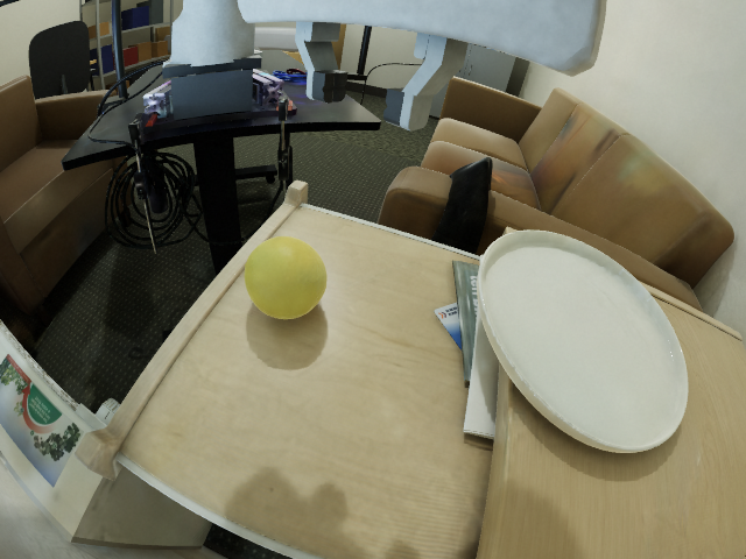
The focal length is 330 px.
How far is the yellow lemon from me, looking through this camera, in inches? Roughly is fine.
9 inches.

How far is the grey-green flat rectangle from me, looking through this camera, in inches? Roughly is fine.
12 inches.

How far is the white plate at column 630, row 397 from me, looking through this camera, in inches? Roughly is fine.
8 inches.

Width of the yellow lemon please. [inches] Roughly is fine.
3 inches.

